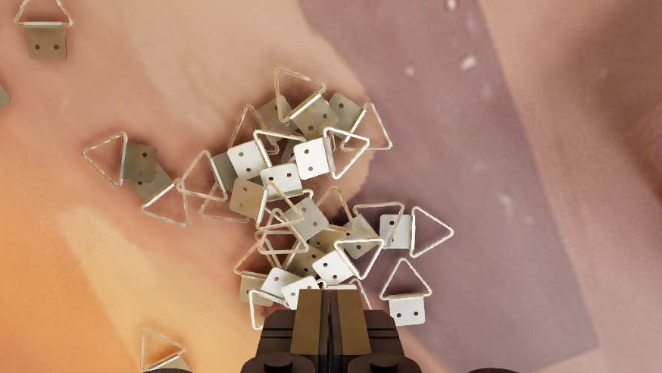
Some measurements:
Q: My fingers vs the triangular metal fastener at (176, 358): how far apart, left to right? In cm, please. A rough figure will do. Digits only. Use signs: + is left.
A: 6
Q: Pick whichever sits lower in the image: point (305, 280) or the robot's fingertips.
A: the robot's fingertips
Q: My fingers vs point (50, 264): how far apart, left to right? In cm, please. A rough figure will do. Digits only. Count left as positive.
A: 12
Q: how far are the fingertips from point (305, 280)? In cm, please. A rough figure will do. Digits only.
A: 12
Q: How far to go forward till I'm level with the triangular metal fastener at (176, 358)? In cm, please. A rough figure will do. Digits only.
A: 13
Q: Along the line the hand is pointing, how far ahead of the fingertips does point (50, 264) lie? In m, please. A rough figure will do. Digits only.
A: 0.13
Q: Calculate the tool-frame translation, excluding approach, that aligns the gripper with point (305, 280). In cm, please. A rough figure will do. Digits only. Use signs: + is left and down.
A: [1, 3]
